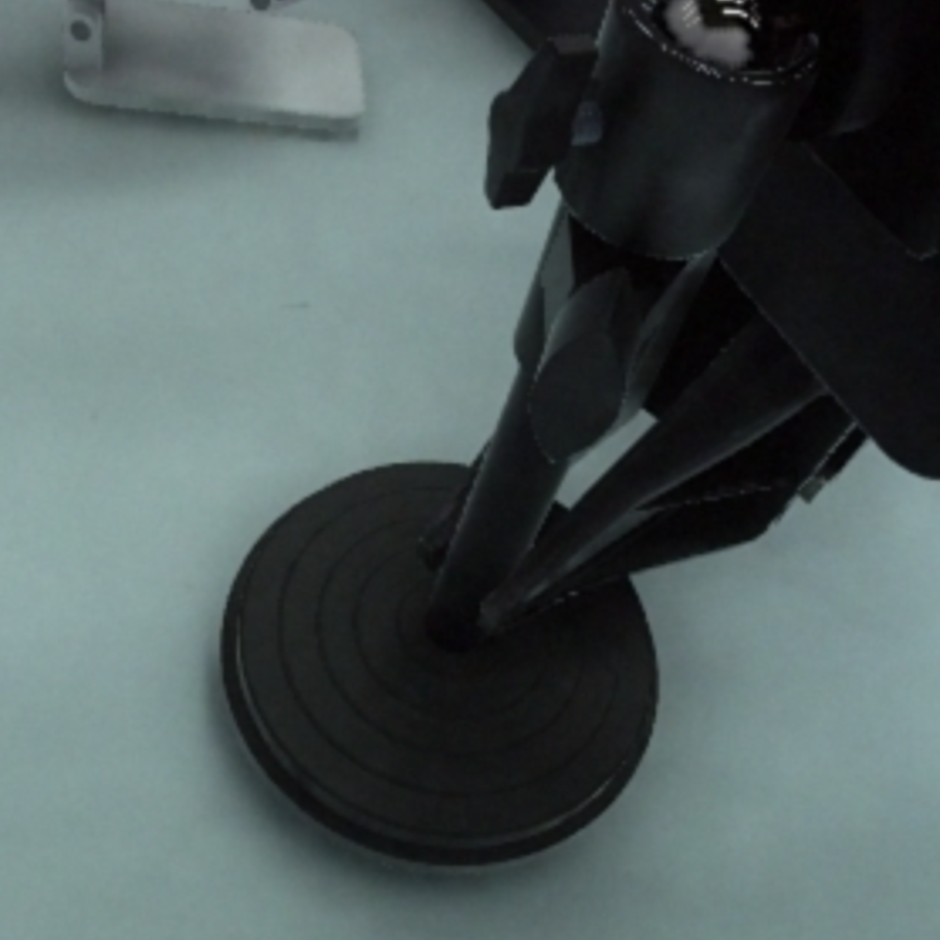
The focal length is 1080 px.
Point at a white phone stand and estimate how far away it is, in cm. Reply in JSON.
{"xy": [163, 38], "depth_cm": 41.5}
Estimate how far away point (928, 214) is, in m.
0.14
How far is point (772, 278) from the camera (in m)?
0.19
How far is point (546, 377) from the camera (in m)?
0.14
